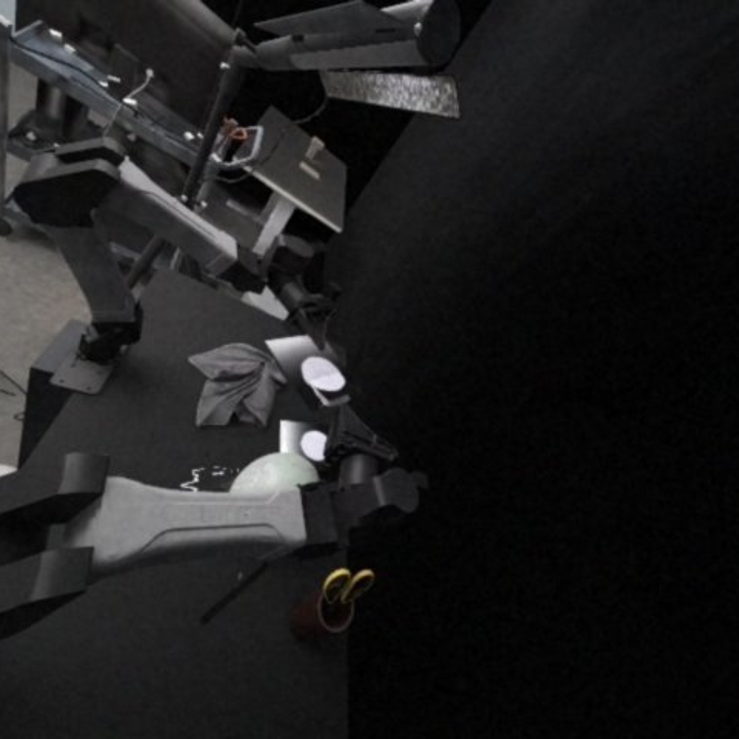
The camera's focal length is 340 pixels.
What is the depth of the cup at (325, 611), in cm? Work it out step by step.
True size ≈ 12.8 cm
Edge pixels: (289, 624), (353, 603)
Size in the image = √((353 − 289)² + (624 − 603)²) = 67 px
Depth = focal length × true size / size in the image = 340 × 12.8 / 67 = 65.0 cm
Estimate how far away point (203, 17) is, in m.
1.205
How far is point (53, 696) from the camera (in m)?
0.434
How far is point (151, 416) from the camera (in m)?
0.701
